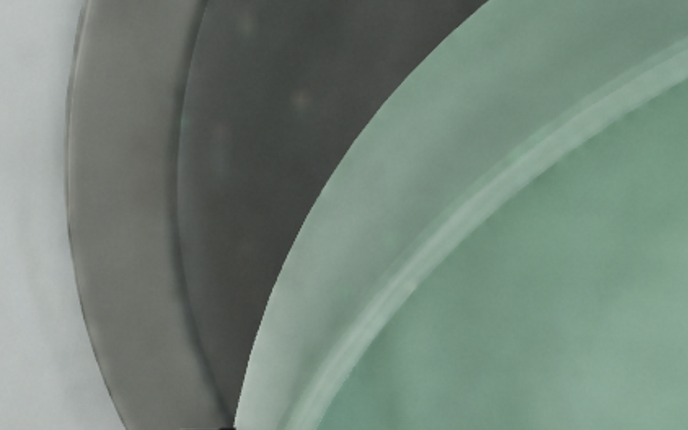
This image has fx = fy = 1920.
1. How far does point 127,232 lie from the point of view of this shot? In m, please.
0.198 m
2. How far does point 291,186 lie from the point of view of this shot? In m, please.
0.240 m
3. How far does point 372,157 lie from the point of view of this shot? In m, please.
0.145 m
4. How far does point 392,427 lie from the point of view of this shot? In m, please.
0.191 m
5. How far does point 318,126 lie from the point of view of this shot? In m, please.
0.245 m
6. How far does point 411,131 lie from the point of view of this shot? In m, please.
0.141 m
